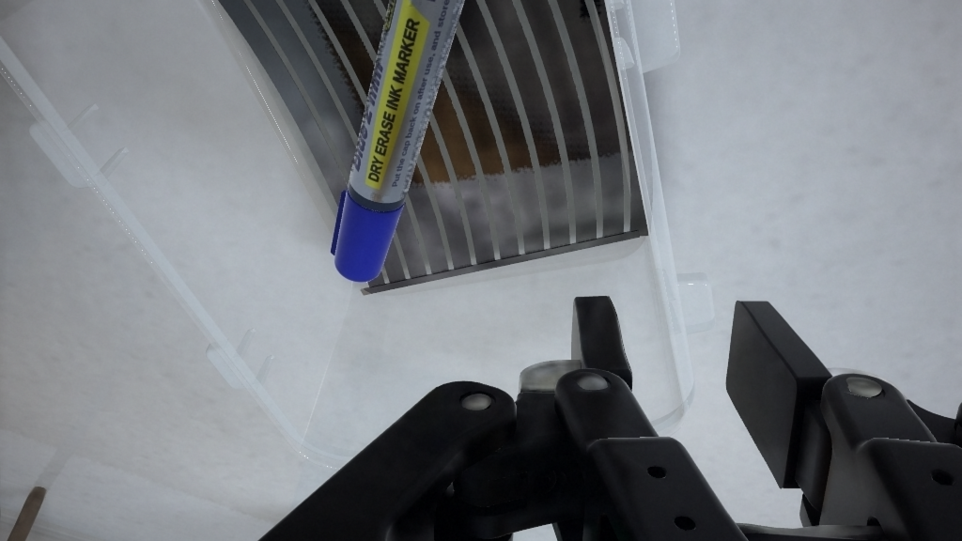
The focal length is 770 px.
remaining stroke from the gripper tips to the blue whiteboard marker near (417, 30): 0.05 metres
fingertip distance (the slatted grate near (530, 214)): 0.10 metres
pre-approach gripper alignment for the blue whiteboard marker near (417, 30): Left: 0.06 metres and up: 0.06 metres
gripper-frame up/down to the point at (928, 408): Down: 0.09 metres
required lateral move for the point at (228, 499): Left
